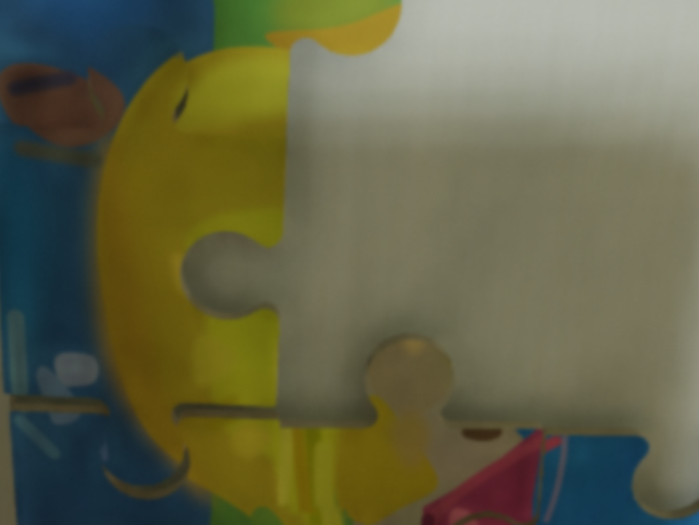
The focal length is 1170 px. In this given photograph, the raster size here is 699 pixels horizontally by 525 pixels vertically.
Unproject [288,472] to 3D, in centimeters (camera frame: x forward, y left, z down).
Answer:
(12.7, 0.7, 2.3)

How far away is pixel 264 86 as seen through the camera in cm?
11.4

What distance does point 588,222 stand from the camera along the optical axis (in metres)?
0.121

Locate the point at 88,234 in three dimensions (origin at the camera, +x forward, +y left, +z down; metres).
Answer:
(0.118, 0.026, -0.003)

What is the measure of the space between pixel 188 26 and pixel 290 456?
47 mm

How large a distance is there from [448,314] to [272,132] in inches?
1.07

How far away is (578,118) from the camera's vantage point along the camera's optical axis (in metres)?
0.117

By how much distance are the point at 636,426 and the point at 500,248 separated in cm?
2.6

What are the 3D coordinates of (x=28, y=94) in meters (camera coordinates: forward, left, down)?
(0.113, 0.031, -0.016)

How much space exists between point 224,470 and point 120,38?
0.047 meters

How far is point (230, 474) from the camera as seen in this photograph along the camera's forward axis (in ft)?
0.417

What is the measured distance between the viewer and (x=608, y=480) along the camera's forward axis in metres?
0.128

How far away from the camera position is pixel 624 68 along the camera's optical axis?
0.116 m

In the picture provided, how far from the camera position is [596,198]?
0.120m

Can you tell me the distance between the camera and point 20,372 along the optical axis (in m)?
0.123

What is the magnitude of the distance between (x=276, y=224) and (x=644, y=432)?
4.7 centimetres

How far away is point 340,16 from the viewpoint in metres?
0.112

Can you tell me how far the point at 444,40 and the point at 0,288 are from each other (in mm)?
52
